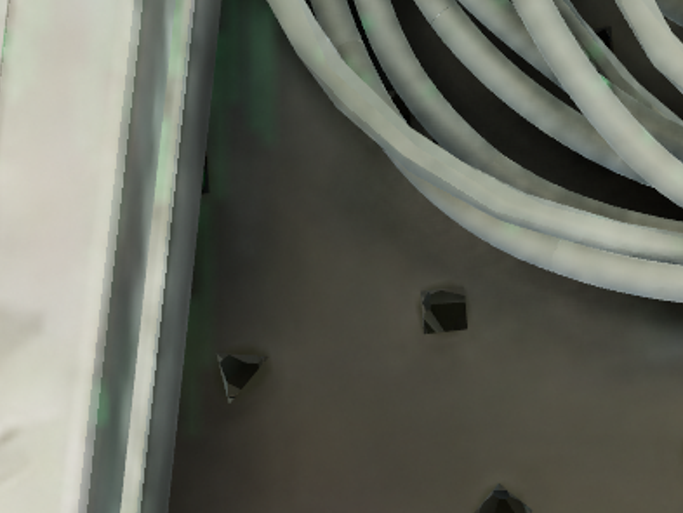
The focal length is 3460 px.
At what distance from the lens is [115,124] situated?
0.378 m

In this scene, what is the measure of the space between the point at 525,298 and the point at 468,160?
0.058ft

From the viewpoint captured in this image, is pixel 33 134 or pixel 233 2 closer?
pixel 33 134

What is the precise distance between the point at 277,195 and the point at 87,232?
4.4cm

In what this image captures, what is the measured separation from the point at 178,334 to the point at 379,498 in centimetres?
3.0

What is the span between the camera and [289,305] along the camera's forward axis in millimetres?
412

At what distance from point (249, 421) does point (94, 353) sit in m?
0.041

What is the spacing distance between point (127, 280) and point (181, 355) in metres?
0.029

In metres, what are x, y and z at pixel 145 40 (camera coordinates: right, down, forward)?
(-0.022, -0.024, 0.383)

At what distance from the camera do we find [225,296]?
413mm

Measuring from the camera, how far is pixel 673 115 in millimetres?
401

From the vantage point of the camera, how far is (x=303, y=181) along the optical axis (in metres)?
0.415

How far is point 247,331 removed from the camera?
0.412 m

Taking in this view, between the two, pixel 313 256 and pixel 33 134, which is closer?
pixel 33 134

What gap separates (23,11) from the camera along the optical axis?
15.08 inches

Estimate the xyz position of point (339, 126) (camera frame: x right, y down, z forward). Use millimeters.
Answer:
(0, -16, 416)

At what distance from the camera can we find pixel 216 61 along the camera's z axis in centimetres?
42.0

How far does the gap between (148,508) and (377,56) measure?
6.0cm

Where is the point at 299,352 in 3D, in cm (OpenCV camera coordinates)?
(-0.5, 1.1, 41.0)

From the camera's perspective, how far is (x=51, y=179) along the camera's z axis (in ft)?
1.240
